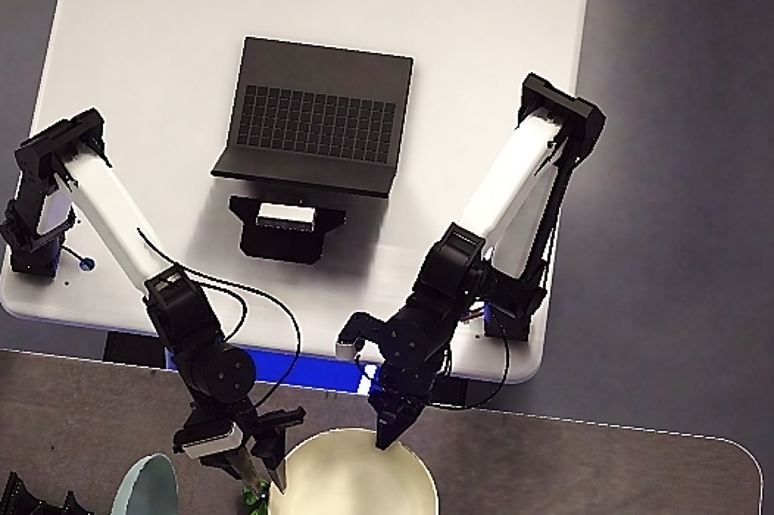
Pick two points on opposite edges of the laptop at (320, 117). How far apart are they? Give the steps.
Real size ≈ 22.0 cm
Endpoints: (232, 106), (402, 128)
Size in the image = √((402 - 232)² + (128 - 106)²) = 171 px
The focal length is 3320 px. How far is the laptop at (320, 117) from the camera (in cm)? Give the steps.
Distance from the camera = focal length × real size / size in the image = 3320 × 22.0 / 171 = 427.1 cm
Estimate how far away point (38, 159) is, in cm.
371.0
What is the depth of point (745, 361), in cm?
497.3
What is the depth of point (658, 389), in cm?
494.9
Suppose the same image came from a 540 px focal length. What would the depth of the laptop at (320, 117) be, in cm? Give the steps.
Distance from the camera = focal length × real size / size in the image = 540 × 22.0 / 171 = 69.5 cm
